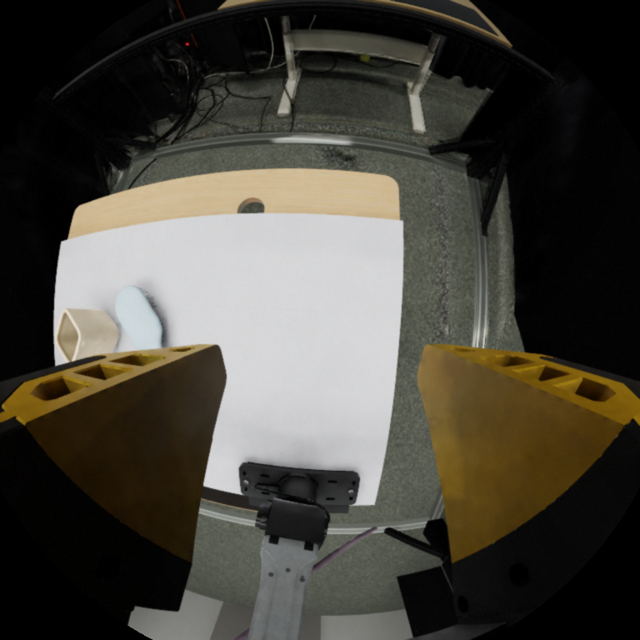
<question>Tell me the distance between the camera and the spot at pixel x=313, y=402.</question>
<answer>362 millimetres</answer>
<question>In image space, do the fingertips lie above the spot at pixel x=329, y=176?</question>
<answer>no</answer>
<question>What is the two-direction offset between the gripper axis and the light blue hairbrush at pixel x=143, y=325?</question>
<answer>left 277 millimetres / down 106 millimetres</answer>
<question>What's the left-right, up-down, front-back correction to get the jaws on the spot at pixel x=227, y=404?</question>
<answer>left 149 millimetres / down 239 millimetres / forward 208 millimetres</answer>
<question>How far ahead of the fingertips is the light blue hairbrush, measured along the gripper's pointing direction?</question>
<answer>226 millimetres</answer>
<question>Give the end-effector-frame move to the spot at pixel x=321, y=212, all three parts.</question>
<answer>right 2 millimetres / up 35 millimetres / forward 355 millimetres</answer>
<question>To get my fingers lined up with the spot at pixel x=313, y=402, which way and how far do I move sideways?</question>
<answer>left 10 millimetres</answer>
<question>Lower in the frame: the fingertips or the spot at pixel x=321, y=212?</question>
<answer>the fingertips</answer>
